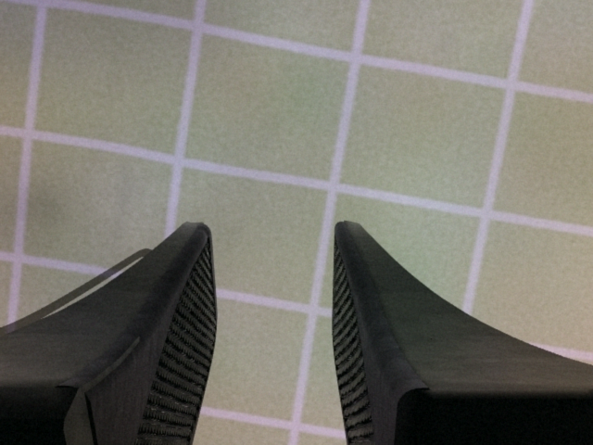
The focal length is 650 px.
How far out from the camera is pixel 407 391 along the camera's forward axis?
0.168 feet

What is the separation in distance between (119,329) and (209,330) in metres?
0.044

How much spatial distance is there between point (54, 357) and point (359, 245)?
0.053 meters

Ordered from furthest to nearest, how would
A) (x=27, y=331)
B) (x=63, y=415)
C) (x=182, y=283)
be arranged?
(x=182, y=283), (x=27, y=331), (x=63, y=415)

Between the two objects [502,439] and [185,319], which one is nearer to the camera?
[502,439]

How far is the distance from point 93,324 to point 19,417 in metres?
0.026

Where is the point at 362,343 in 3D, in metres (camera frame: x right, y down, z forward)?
(0.008, 0.015, 0.080)

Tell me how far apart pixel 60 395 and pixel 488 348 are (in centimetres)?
4.1

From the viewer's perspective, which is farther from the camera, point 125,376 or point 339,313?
point 339,313

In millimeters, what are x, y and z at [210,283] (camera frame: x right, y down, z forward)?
(-16, 11, 117)

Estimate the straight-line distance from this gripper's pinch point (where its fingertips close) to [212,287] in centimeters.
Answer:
1.2

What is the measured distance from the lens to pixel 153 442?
0.075 meters

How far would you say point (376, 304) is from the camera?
0.265ft

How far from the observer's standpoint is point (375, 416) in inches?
2.60

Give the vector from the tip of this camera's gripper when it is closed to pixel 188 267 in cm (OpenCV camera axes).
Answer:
(-1.2, -0.1, -2.5)

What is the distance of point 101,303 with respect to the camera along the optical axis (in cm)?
8.1

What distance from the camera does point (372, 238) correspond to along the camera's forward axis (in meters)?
0.106

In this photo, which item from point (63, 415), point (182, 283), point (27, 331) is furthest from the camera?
point (182, 283)

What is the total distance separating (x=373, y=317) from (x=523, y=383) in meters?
0.026

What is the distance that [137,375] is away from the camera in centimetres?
6.8

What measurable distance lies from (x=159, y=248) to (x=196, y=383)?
2.3 cm

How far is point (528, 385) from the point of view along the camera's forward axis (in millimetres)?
52

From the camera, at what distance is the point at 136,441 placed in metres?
0.067

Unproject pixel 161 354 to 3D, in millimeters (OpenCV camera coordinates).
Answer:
(-17, 17, 83)

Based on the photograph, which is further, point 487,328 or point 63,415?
point 487,328

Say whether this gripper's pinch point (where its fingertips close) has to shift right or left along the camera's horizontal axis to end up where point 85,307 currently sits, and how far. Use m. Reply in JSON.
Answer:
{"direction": "left", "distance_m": 0.022}
